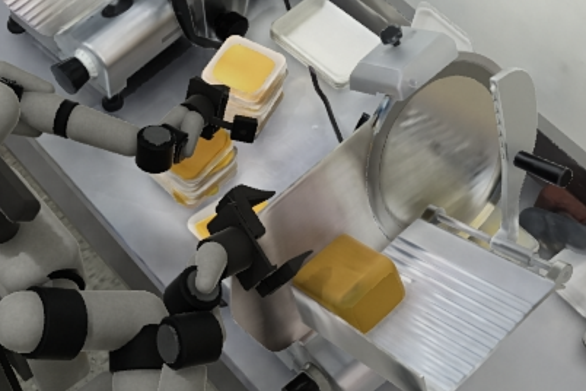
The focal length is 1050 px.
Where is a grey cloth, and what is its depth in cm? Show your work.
Location: (567, 231)
Endpoints: (554, 250), (567, 218)
Size in the image = sqrt((567 - 554)**2 + (250 - 218)**2) = 35 px
Physical size ~ 6.3 cm
Depth = focal length * physical size / size in the image = 1050 * 6.3 / 35 = 189.0 cm
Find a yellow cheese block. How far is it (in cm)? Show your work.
Location: (340, 272)
Endpoints: (317, 255), (394, 309)
Size in the image = sqrt((394 - 317)**2 + (309 - 255)**2) = 94 px
Physical size ~ 13.9 cm
Depth = focal length * physical size / size in the image = 1050 * 13.9 / 94 = 155.3 cm
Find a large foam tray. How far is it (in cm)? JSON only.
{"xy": [318, 26], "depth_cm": 210.7}
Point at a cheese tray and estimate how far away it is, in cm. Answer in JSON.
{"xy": [238, 72], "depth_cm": 194.8}
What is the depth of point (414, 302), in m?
1.548
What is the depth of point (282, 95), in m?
2.019
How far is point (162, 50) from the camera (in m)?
2.055
